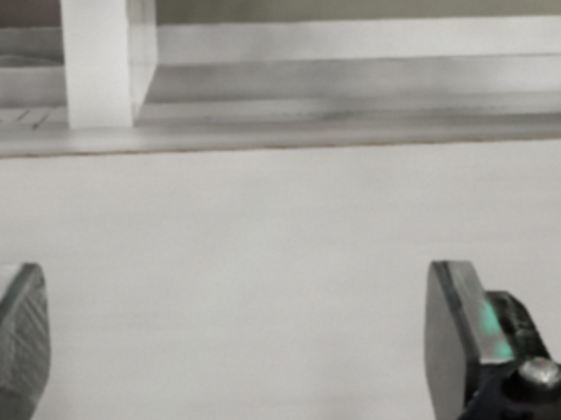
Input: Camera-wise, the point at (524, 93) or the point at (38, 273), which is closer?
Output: point at (38, 273)
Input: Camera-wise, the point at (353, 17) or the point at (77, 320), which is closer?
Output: point at (77, 320)
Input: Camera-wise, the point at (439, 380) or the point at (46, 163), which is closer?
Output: point at (439, 380)
